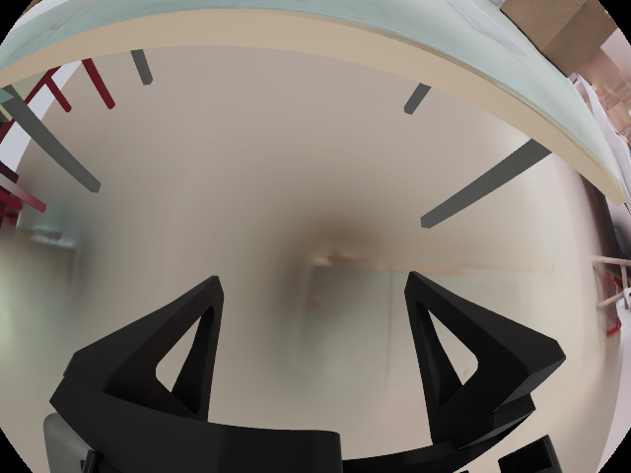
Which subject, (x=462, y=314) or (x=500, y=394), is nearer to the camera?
(x=500, y=394)

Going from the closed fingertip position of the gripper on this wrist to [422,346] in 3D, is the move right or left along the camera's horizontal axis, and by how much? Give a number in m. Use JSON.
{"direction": "right", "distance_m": 0.046}

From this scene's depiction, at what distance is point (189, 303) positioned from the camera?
0.082m

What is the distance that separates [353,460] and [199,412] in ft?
0.201

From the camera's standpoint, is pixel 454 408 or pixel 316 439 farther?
pixel 454 408

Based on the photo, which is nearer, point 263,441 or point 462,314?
point 263,441

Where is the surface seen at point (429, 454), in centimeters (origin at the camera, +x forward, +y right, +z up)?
(5.8, 3.9, -7.5)

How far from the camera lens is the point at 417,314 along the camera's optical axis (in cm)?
10.3

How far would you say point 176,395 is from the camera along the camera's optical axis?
0.080 meters

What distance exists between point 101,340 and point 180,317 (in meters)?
0.030

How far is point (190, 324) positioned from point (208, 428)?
0.054 metres

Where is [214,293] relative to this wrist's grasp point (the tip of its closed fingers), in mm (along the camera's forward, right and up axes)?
(-11, -45, -3)

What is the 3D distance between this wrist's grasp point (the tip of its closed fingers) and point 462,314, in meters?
0.067

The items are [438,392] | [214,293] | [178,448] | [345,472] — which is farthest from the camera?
[214,293]

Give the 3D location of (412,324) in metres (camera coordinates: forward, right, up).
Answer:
(0.107, 0.045, -0.041)

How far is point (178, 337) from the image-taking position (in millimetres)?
72

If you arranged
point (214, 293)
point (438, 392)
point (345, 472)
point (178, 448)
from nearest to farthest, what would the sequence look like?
point (178, 448)
point (345, 472)
point (438, 392)
point (214, 293)

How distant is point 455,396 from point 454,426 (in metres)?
0.012

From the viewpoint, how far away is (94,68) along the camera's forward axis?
44.6 centimetres

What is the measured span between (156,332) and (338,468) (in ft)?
0.195

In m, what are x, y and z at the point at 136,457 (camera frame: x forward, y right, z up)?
(0.027, -0.035, -0.043)

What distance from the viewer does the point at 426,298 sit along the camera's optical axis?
94 mm

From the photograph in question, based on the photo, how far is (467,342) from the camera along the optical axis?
0.064m

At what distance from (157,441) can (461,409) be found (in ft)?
0.285

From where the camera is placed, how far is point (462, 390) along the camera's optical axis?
0.063 metres

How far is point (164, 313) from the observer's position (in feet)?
0.232
